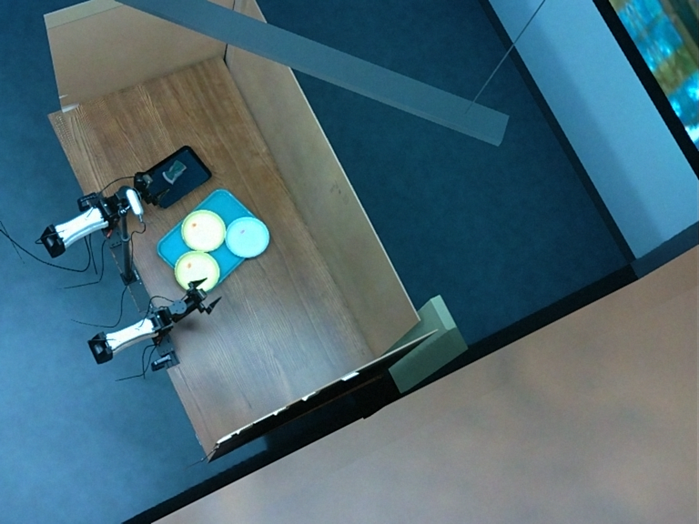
**Tell me how wide the rimmed plate located at (241, 234) is.**
The rimmed plate located at (241, 234) measures 0.18 m across.

**Estimate the camera's range to the teal tray located at (226, 200).**
The z-distance from the camera to the teal tray located at (226, 200) is 4.34 m.

